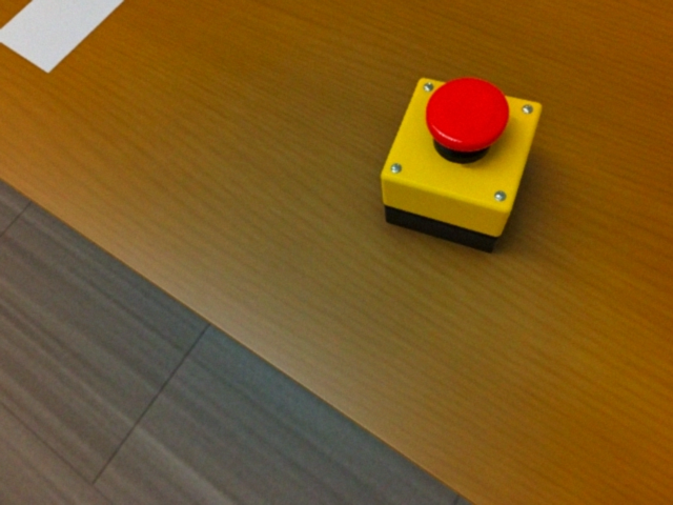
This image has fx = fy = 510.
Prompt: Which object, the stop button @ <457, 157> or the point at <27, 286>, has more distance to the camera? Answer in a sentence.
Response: Between the point at <27, 286> and the stop button @ <457, 157>, the one that lies farther from the camera is the point at <27, 286>.

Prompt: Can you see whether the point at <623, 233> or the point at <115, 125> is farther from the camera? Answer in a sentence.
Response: Comparing how far the point at <623, 233> and the point at <115, 125> are from the camera, the farther is the point at <115, 125>.

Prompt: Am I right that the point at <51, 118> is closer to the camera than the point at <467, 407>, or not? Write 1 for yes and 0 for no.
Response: 0

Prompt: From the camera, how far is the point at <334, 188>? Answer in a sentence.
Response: The picture puts the point at <334, 188> at a depth of 33.0 centimetres.

